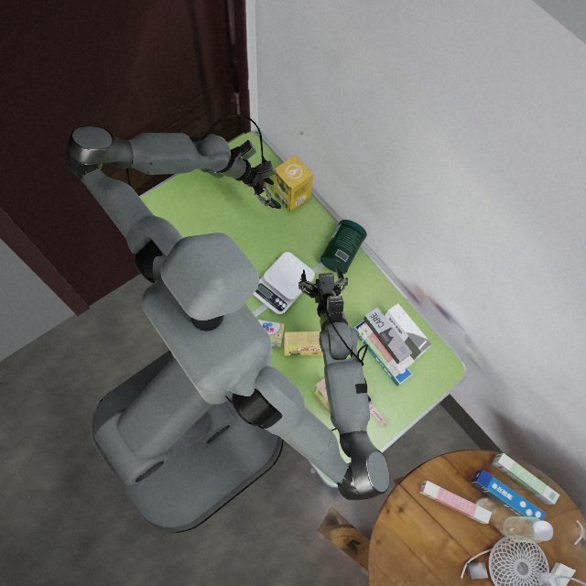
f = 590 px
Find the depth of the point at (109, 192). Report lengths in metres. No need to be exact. Approximately 1.4 m.
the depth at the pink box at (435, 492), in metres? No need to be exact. The depth is 1.7 m.
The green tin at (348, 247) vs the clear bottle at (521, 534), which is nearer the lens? The closer one is the clear bottle.
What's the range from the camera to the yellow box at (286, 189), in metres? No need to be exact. About 2.0 m.
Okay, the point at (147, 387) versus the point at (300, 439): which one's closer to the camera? The point at (300, 439), I think.
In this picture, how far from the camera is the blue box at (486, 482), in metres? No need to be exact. About 1.7 m.
